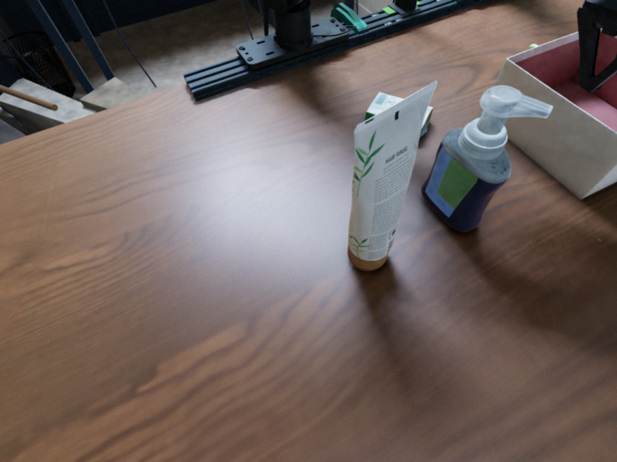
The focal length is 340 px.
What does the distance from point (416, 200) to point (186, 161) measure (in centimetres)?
33.2

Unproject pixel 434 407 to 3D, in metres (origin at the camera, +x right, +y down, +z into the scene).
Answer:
(0.117, 0.164, 0.321)

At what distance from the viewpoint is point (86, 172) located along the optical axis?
500 millimetres

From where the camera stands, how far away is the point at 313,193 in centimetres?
46.5

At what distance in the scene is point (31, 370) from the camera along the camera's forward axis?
35.2 cm

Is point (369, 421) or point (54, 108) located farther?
point (54, 108)

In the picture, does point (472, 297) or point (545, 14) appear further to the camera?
point (545, 14)

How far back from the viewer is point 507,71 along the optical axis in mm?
465

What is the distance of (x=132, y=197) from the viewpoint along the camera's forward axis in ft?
1.548

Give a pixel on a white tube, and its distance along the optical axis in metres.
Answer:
(381, 163), 0.262 metres

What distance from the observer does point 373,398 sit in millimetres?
327

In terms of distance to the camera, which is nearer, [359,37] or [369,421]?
[369,421]

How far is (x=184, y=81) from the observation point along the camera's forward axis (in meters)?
1.867

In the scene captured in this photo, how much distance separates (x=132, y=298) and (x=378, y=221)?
0.288 meters

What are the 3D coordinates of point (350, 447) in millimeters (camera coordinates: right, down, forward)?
(38, 193, 306)

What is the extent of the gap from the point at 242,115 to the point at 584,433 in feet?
1.863

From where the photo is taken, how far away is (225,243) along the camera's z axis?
42.6 cm

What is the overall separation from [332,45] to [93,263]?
531mm
